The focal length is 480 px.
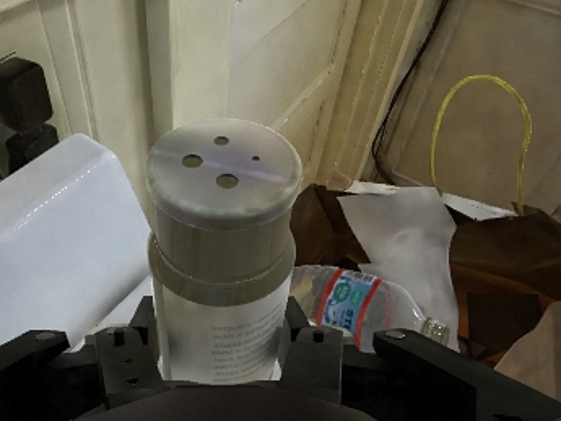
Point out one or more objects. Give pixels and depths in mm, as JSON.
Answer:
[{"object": "white label jar", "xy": [243, 247], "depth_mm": 117}]

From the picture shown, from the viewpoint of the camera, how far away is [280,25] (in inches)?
33.86

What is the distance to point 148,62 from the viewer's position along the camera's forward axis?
356mm

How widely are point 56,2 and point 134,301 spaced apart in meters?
0.17

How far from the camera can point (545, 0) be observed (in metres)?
1.16

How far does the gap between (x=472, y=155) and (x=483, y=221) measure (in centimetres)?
112.9

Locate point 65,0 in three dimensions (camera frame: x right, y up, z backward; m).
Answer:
(-0.126, 0.122, -0.262)

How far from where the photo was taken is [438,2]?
1.26m

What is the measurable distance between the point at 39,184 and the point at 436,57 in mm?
1295

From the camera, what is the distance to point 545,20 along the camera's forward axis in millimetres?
1194

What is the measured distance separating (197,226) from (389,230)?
40.2cm

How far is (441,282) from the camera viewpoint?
1.590 ft

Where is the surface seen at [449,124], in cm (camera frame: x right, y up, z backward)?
(47.0, 25.4, -147.6)

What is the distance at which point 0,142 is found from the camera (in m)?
0.25

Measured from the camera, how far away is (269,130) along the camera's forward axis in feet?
0.43
